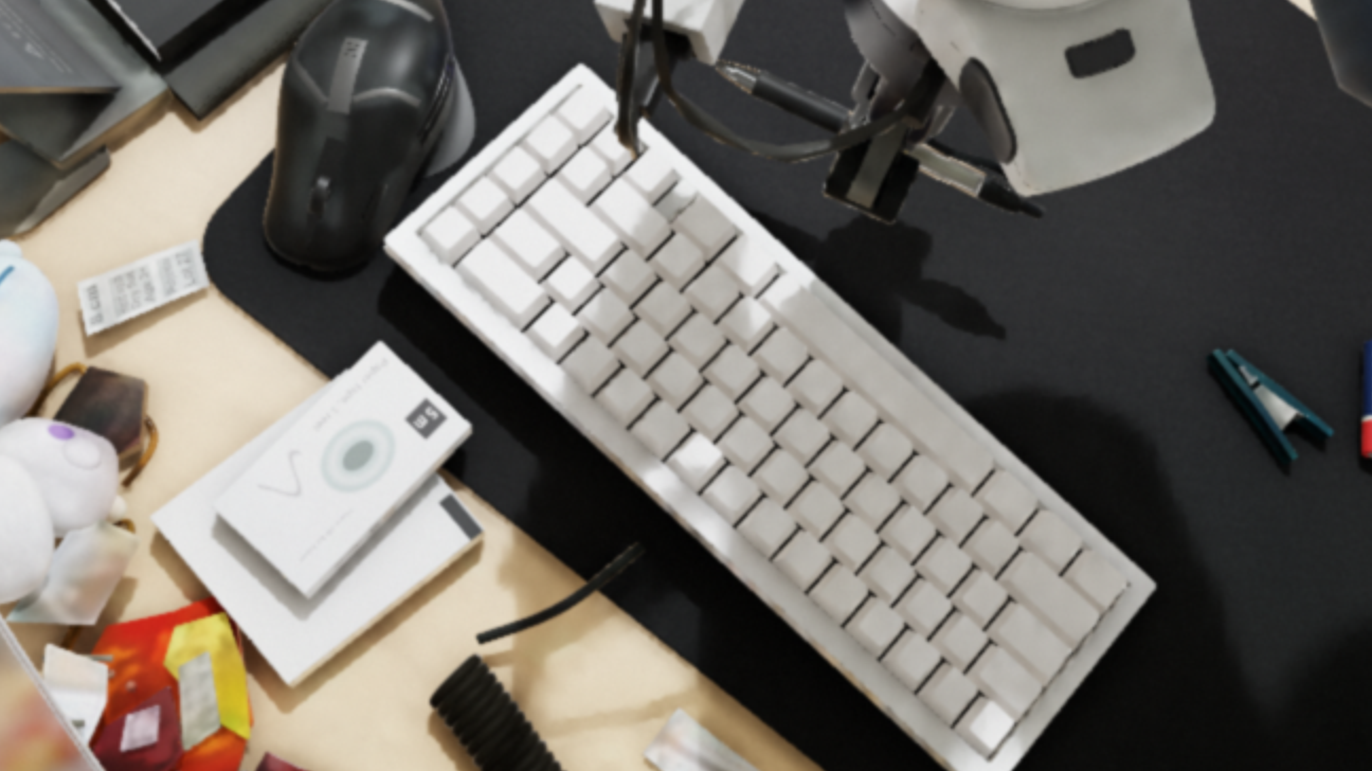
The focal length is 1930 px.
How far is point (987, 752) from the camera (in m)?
0.741
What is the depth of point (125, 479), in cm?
76.1
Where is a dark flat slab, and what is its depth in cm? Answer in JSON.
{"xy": [261, 32], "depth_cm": 80.6}
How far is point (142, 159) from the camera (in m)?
0.798
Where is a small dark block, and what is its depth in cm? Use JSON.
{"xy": [128, 420], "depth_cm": 76.0}
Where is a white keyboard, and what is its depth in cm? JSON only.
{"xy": [809, 490], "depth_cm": 75.9}
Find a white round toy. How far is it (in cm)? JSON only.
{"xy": [43, 503], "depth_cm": 71.8}
